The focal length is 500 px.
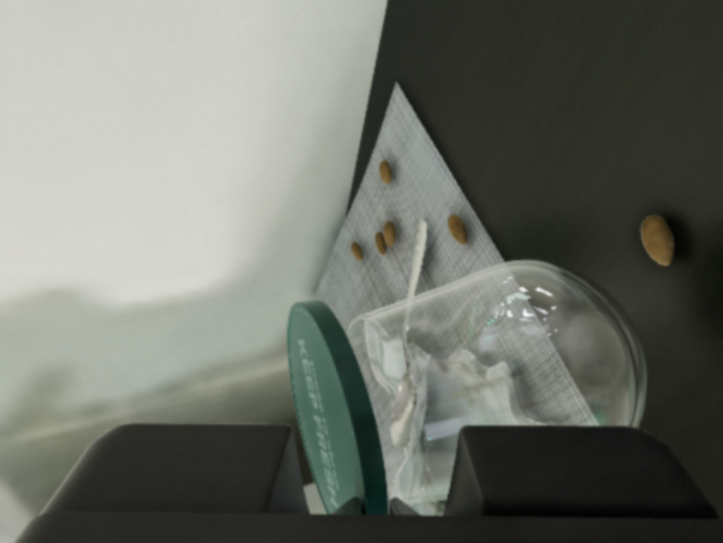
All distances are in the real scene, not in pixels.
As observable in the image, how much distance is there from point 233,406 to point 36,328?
29.2 cm

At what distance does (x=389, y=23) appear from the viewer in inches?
13.83

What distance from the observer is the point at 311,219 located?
19.21 inches

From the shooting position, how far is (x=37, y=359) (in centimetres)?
48.2

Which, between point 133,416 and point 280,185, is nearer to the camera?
point 280,185

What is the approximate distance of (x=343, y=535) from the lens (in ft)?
0.122

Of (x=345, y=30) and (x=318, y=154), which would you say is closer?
(x=345, y=30)

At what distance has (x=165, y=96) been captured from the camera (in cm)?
34.9

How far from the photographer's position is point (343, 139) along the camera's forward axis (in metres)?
0.434

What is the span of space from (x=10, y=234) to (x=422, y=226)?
31.0 cm

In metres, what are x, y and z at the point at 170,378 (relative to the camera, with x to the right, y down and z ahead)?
(-0.224, 0.125, 0.583)

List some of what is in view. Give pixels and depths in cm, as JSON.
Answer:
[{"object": "round green disc", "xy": [315, 333], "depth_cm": 16.2}, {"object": "almond", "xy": [650, 231], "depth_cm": 18.5}, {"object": "spoon", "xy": [417, 260], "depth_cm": 34.8}]

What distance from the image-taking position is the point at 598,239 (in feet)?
0.715

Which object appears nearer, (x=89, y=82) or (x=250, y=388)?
(x=89, y=82)

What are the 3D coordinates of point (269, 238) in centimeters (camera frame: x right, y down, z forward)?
(-9.0, -3.2, 48.4)

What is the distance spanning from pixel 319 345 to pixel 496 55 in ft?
0.611

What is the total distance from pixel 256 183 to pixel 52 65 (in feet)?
0.545

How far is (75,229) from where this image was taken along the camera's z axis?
397mm
